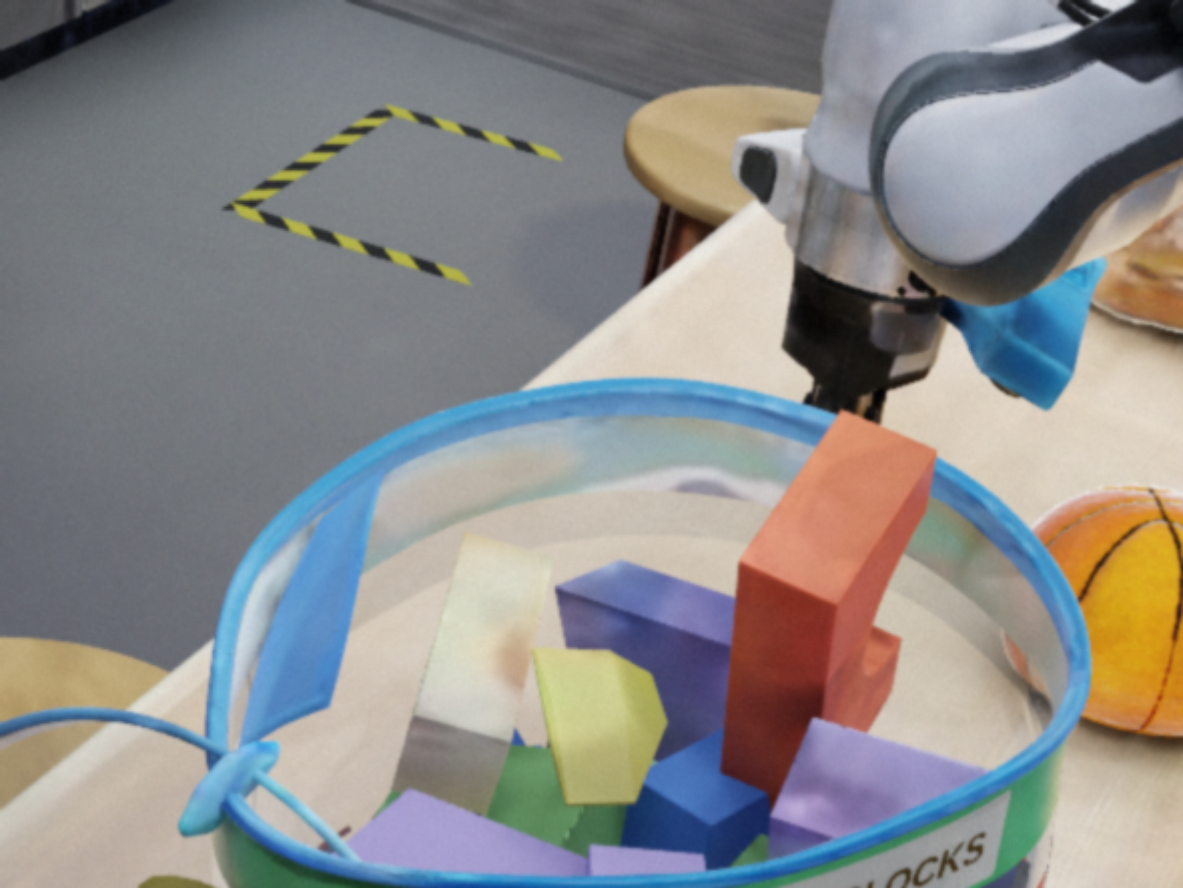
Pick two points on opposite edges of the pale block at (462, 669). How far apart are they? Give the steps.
Real size ≈ 3.4 cm
Opposite edges: (427, 660), (523, 687)
Size in the image = √((523 − 427)² + (687 − 660)²) = 100 px
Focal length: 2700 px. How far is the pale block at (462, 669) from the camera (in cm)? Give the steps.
Distance from the camera = focal length × real size / size in the image = 2700 × 3.4 / 100 = 91.8 cm
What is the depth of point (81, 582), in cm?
301.3
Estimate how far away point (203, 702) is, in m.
1.249
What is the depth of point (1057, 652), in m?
0.903
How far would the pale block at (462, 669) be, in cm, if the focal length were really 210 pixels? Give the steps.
Distance from the camera = focal length × real size / size in the image = 210 × 3.4 / 100 = 7.1 cm
